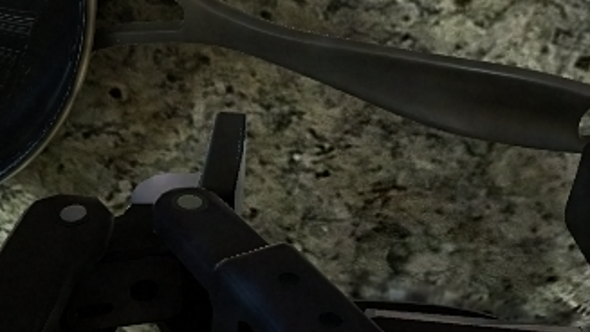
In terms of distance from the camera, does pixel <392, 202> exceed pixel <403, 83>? Yes
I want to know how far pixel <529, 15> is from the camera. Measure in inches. 12.1
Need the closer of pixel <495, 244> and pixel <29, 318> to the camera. pixel <29, 318>
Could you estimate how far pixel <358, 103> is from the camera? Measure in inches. 13.3
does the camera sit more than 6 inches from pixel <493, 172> Yes
